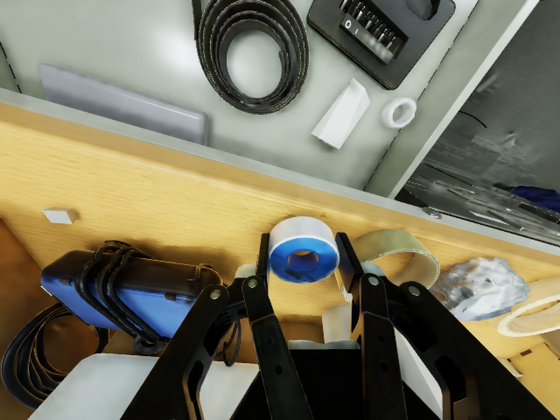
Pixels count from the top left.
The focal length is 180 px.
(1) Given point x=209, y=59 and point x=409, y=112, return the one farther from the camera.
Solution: Point x=409, y=112.
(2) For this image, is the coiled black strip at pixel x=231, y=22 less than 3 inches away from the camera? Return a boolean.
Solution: False
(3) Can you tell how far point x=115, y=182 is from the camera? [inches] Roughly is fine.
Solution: ~5 inches.
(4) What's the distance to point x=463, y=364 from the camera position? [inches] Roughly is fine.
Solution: ~3 inches.
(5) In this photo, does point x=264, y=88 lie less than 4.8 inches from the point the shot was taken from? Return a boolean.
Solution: False
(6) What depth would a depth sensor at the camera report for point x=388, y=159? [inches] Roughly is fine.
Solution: ~10 inches.
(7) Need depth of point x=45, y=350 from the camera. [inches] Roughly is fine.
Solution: ~7 inches.
